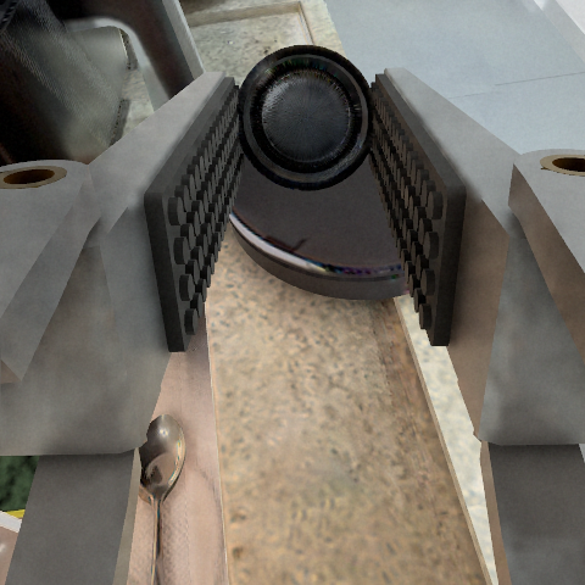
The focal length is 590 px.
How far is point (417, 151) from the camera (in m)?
0.08
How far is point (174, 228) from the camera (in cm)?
6.6
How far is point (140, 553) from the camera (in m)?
0.41
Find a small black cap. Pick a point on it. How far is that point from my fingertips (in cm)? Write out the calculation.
Where the fingertips would meet: pixel (305, 124), depth ≈ 12.7 cm
Small black cap: pixel (323, 123), depth ≈ 13.3 cm
Forward = object depth − fingertip depth = 13.3 − 12.7 = 0.6 cm
Right of the fingertips ≈ 0.4 cm
Down from the fingertips ≈ -0.2 cm
Straight-line distance = √(forward² + right² + down²) = √(0.6² + 0.4² + (-0.2)²) = 0.7 cm
